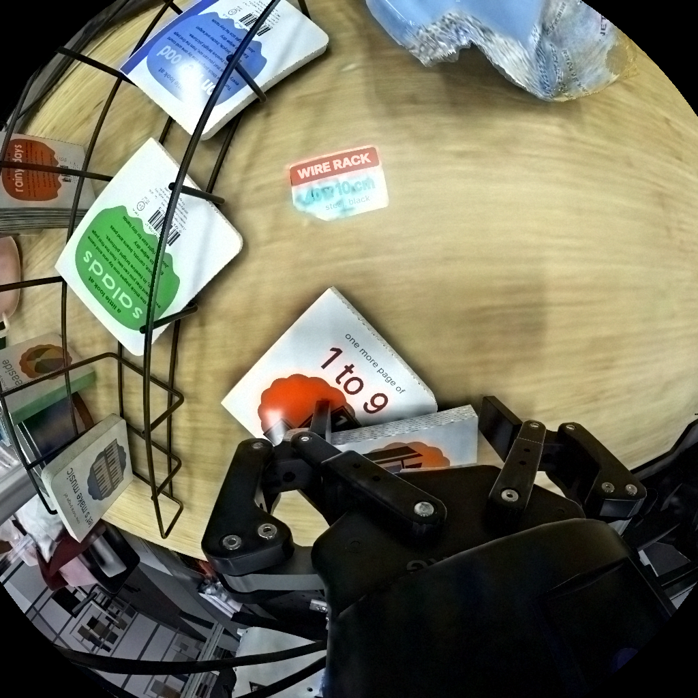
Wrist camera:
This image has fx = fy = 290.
Range to the black rack at x=144, y=329 in metres? Digits only.
Answer: 0.11
Range to the spot at pixel x=613, y=348 in metres? Digits only.
Answer: 0.14
Range to the spot at pixel x=95, y=499 in metres? Digits only.
Answer: 0.16
